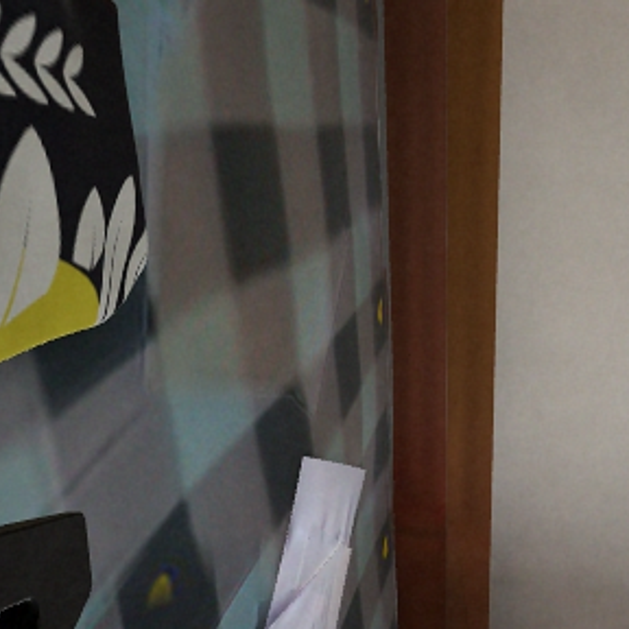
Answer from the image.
> Tell me whether the jaws would still fall short of the spot at (33, 464) once pushed 25 cm along their axis.
No.
> Which way must you shift to be aligned with the spot at (33, 464): left or right?
Left.
